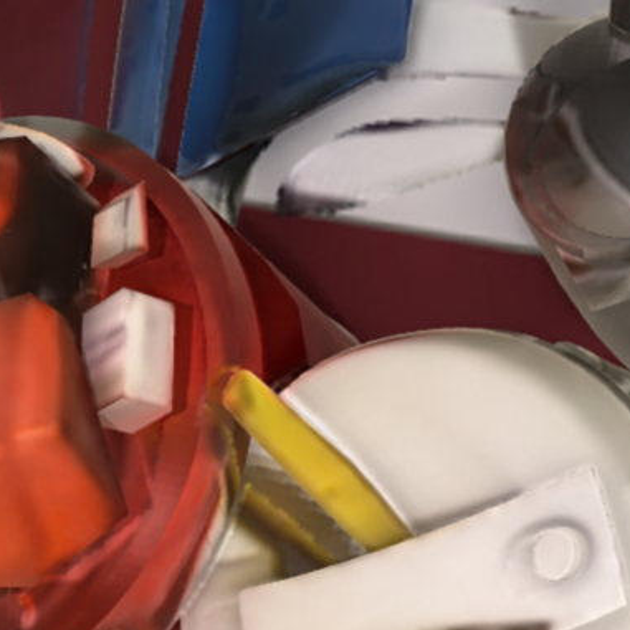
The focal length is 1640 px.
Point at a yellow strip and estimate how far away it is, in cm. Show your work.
Location: (372, 520)
Opposite edges: (297, 482), (333, 446)
Size in pixels = √((333 - 297)² + (482 - 446)²) = 51 px
Real size ≈ 2.0 cm
Distance from the camera = focal length · real size / size in pixels = 1640 · 2.0 / 51 = 64.3 cm
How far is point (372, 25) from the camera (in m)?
0.902
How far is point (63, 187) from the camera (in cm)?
67.7
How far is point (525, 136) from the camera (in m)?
0.644
